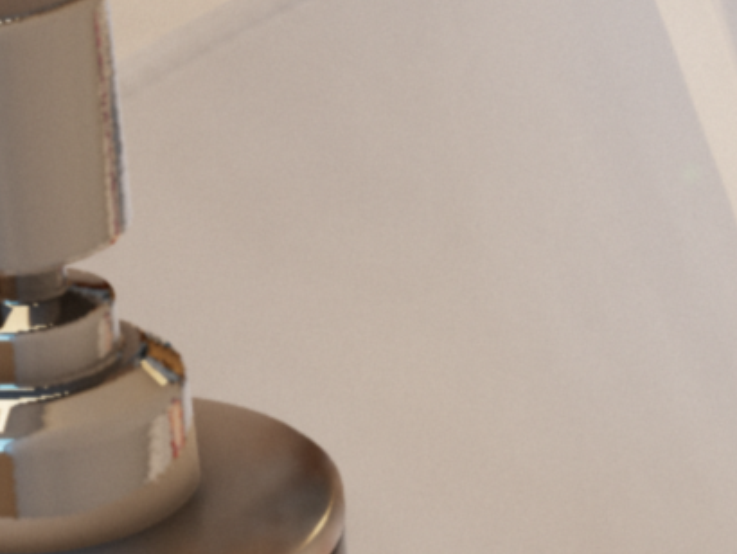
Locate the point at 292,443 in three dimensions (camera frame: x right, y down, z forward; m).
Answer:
(-0.009, 0.019, 0.557)

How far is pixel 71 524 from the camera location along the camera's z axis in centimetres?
53.1

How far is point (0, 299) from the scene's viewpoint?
53.4 centimetres

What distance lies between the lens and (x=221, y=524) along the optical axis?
0.54 metres

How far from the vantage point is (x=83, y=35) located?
0.52 m

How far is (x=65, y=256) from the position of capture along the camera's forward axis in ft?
1.72

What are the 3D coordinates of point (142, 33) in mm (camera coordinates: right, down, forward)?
(-49, -52, 1043)

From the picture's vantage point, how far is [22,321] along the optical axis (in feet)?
1.74

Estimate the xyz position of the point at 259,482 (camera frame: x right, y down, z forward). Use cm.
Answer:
(-1.2, 2.3, 54.5)

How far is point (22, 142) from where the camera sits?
20.39 inches

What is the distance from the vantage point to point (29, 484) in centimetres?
52.9

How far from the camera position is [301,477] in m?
0.55
